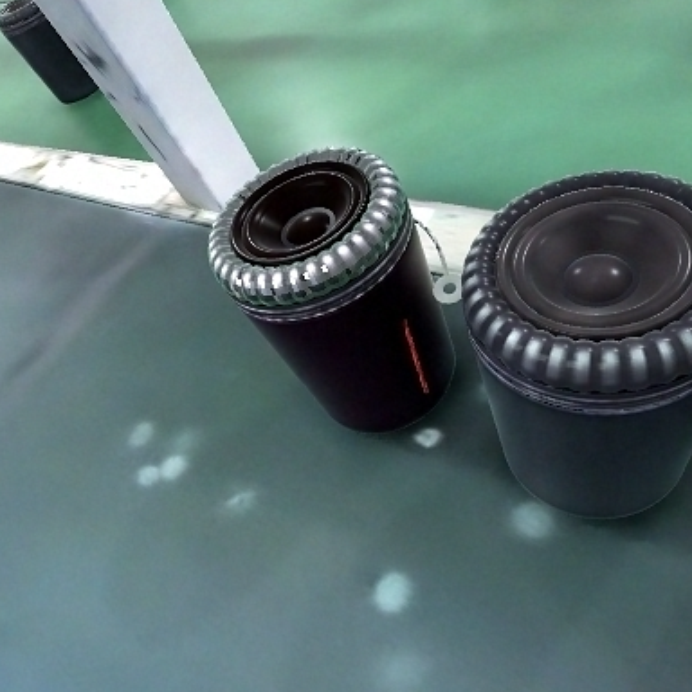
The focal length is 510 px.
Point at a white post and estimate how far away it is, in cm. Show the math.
Position in the image: (143, 63)
Edge pixels: (95, 83), (174, 24)
Apparent size = √((174 − 95)² + (83 − 24)²) = 99 px
True size ≈ 5.2 cm
Distance from the camera = focal length × true size / apparent size = 510 × 5.2 / 99 = 26.8 cm
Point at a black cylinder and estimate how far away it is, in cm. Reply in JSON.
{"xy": [312, 245], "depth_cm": 13.9}
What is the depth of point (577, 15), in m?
0.388
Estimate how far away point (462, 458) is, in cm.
18.8
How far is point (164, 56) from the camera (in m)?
0.260
